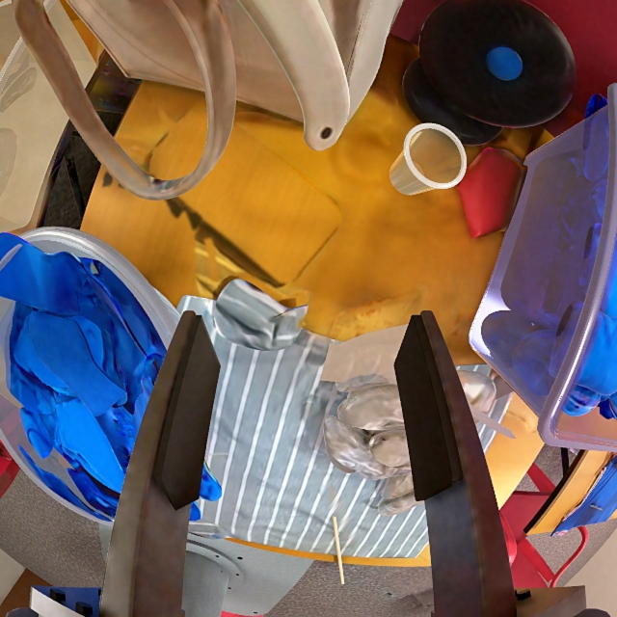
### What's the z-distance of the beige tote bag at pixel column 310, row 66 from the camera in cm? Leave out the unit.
6.3

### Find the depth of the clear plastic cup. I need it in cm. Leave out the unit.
21.4

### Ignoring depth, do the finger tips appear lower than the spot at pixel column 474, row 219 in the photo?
yes

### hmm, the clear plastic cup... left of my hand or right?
right

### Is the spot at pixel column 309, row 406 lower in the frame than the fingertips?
yes

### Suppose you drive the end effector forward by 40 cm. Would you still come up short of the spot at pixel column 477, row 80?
no

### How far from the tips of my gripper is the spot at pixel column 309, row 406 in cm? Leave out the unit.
18.1

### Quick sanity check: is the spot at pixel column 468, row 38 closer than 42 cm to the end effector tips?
yes

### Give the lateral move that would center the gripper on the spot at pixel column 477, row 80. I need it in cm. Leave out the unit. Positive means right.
13.0

